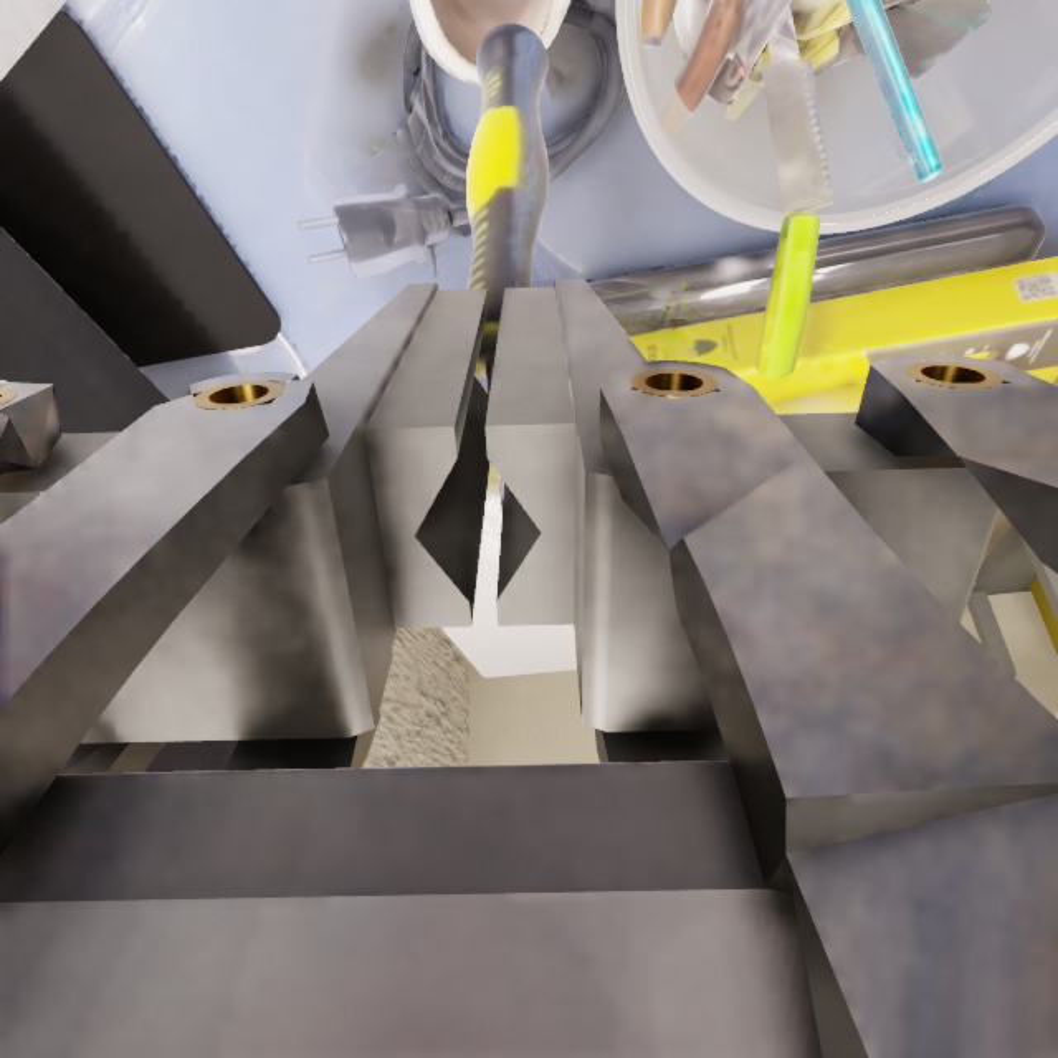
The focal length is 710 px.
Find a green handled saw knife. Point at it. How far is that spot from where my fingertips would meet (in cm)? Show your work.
Where the fingertips would meet: at (498, 361), depth ≈ 11.0 cm
Green handled saw knife: at (797, 262), depth ≈ 24.2 cm
Forward = object depth − fingertip depth = 24.2 − 11.0 = 13.2 cm
Right of the fingertips ≈ 9.6 cm
Down from the fingertips ≈ -6.5 cm
Total distance = √(forward² + right² + down²) = √(13.2² + 9.6² + (-6.5)²) = 17.6 cm
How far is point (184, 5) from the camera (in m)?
0.271
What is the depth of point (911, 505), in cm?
4.8
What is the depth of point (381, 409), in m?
0.063
